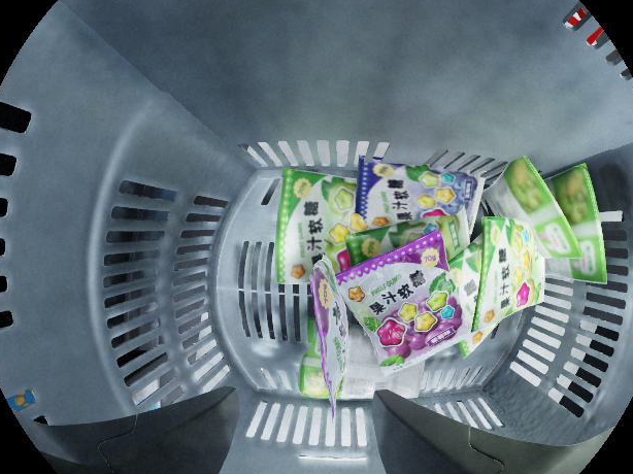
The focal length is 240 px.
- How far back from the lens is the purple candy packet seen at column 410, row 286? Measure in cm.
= 19.8
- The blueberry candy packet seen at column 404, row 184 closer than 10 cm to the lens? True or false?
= False.
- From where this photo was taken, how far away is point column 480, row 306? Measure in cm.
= 20.3
